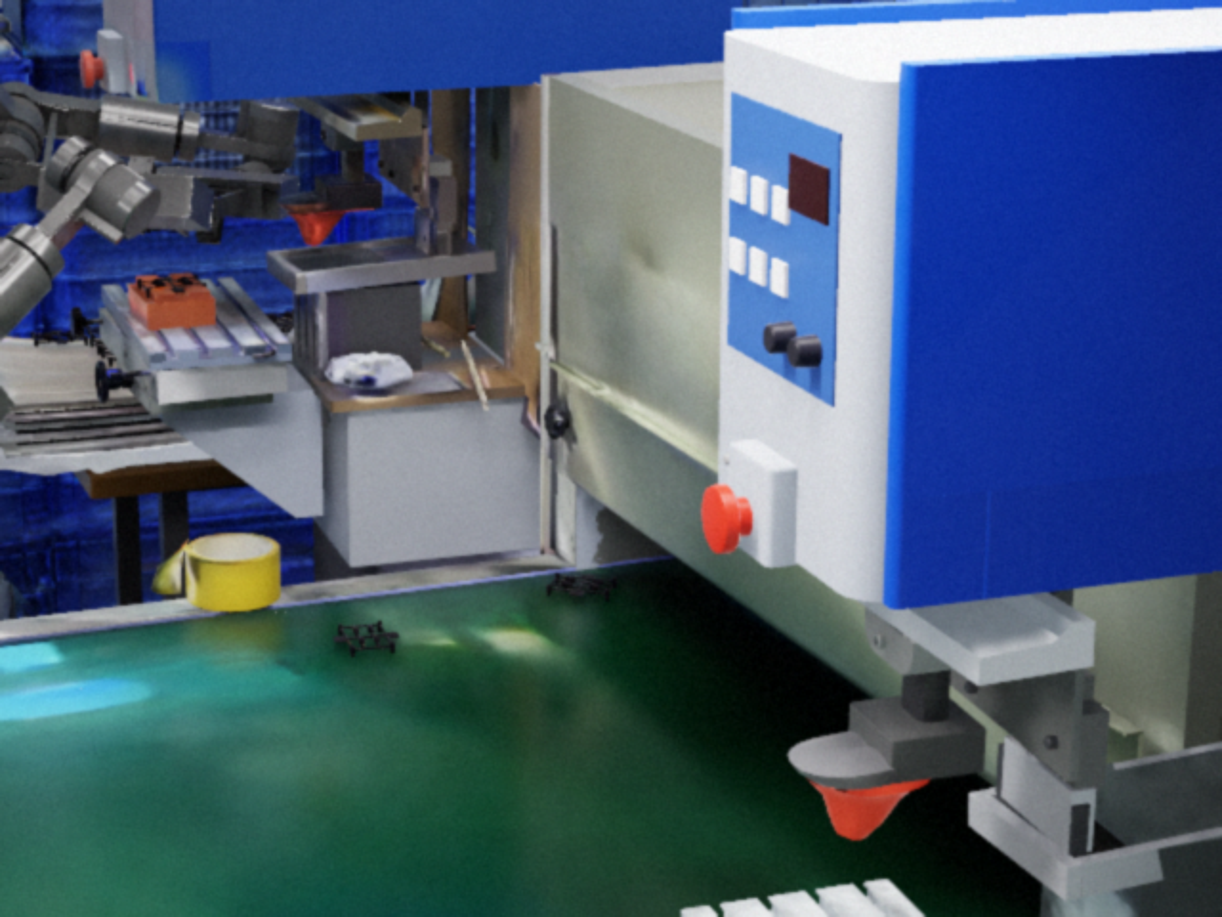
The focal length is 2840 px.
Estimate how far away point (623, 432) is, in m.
2.76
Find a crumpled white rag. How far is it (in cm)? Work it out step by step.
Position in the image: (358, 375)
Opposite edges: (324, 370), (411, 370)
Span in the image = 411 - 324 = 87 px
Real span ≈ 9.2 cm
Depth = focal length × real span / span in the image = 2840 × 9.2 / 87 = 300.3 cm
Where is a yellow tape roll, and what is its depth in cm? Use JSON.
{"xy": [239, 575], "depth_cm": 276.8}
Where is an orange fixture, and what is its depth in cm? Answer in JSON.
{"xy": [165, 306], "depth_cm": 294.6}
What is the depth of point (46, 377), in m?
3.31
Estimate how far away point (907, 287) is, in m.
1.44
